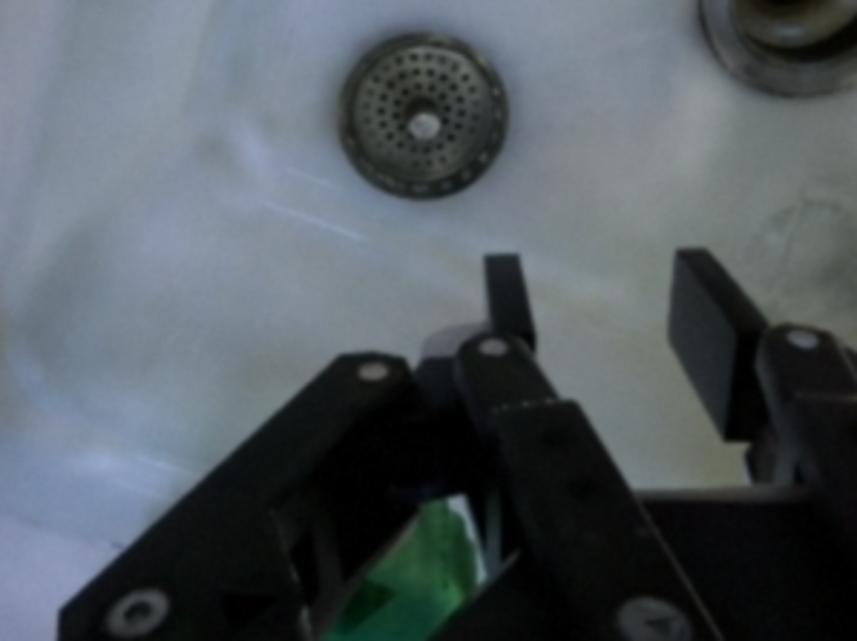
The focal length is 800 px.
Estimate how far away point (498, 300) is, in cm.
14.4
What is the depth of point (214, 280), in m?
0.367
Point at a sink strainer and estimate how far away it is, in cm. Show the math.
Pixel: (429, 107)
Edges: (336, 116), (508, 116)
Size in pixels = 508 − 336 = 172 px
Real size ≈ 8.3 cm
Distance from the camera = focal length × real size / size in pixels = 800 × 8.3 / 172 = 38.6 cm
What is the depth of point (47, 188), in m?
0.249
